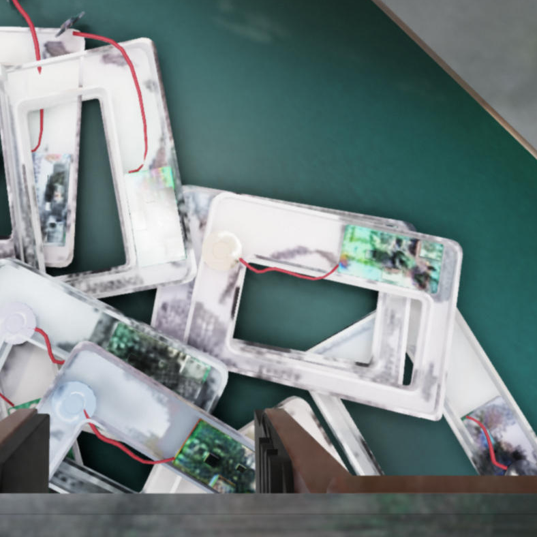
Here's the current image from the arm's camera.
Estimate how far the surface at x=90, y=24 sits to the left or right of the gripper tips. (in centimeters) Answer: left: 3.1
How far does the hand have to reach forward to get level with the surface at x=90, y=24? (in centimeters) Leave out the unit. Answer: 10.9
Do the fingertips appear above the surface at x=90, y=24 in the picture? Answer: no
